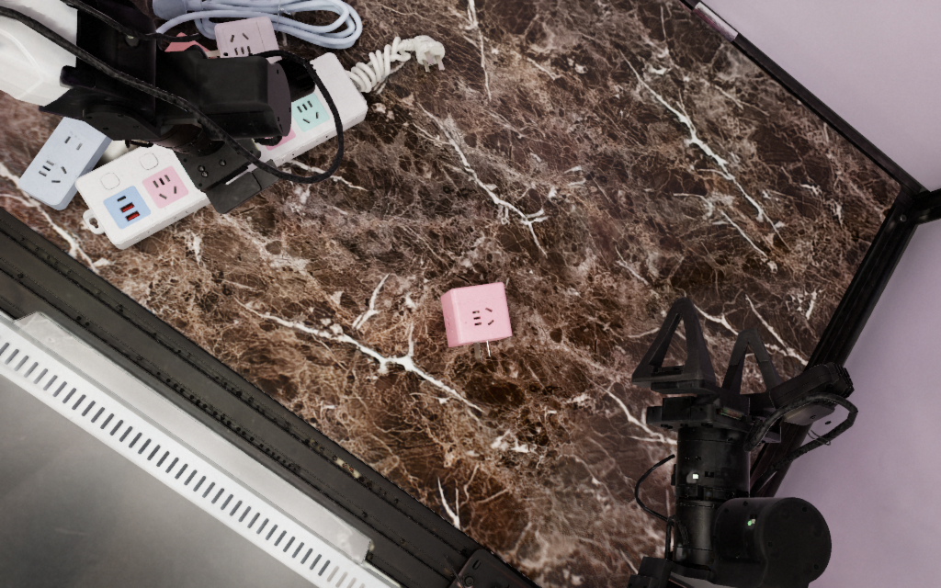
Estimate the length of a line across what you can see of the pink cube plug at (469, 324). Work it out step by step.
Physical size ~ 7.4 cm
Endpoints: (445, 328), (509, 318)
Size in the image = sqrt((509 - 445)**2 + (328 - 318)**2) = 65 px
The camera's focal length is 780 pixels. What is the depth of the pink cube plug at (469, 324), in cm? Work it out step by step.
Depth = focal length * physical size / size in the image = 780 * 7.4 / 65 = 88.8 cm
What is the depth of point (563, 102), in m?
0.945
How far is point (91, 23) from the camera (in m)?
0.505
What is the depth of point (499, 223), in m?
0.903
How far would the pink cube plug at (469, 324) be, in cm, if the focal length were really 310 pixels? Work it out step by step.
Depth = focal length * physical size / size in the image = 310 * 7.4 / 65 = 35.3 cm
